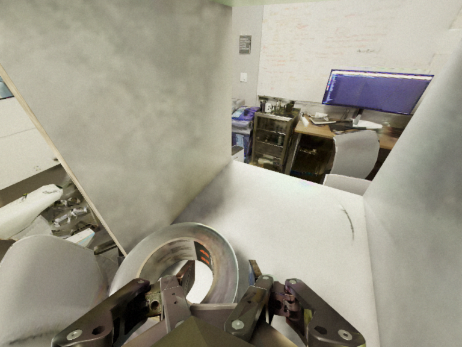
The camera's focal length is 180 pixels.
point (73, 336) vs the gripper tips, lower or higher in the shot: lower
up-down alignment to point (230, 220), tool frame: up by 29 mm
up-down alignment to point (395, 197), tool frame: up by 70 mm
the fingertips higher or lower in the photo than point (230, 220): lower
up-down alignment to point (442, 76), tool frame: up by 213 mm
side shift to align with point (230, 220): right by 8 mm
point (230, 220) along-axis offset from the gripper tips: 117 mm
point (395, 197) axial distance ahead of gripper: 45 mm
